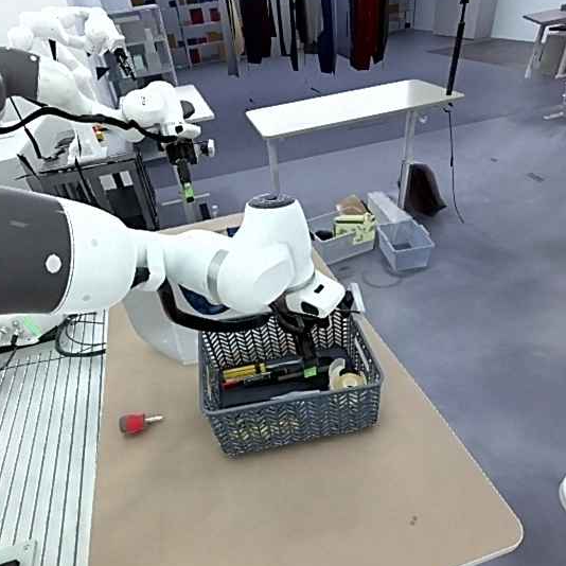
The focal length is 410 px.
**Find the difference in distance from the camera, the spot at (x=379, y=331) versus the grey basket @ (x=320, y=425). Answer in centimeters.**
153.7 centimeters

**In three-dimensional space, how far apart are the grey basket @ (x=320, y=425) and the spot at (x=65, y=334), in centimeters?**
90.4 centimeters

**Does the camera see the spot at (x=456, y=294) at a greater distance than the spot at (x=239, y=375)? (yes/no)**
yes

